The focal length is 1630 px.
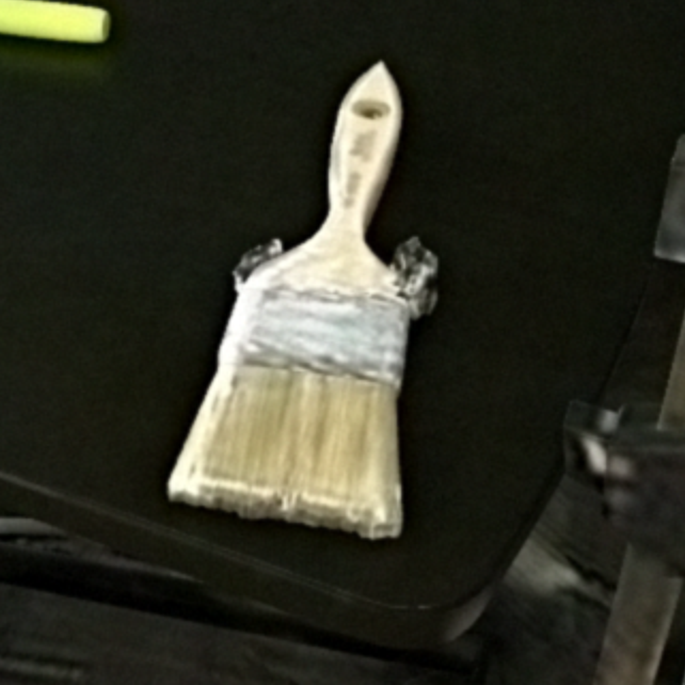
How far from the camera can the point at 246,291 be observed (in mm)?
485

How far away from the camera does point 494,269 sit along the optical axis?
1.710 feet

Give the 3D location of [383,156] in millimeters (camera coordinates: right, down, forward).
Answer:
(13, -61, 538)

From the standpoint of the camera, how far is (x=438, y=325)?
50.0 centimetres

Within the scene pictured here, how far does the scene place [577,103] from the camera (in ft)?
1.945

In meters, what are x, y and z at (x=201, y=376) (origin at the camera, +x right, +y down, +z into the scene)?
(-0.041, 0.010, 0.479)

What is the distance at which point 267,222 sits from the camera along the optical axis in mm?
534

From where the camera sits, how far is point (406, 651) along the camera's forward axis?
3.742 feet

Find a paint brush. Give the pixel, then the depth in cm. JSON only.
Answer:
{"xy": [297, 380], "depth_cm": 46.2}

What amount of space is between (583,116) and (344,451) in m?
0.198

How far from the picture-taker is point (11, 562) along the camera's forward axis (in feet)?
3.891

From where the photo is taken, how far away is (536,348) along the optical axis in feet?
1.622
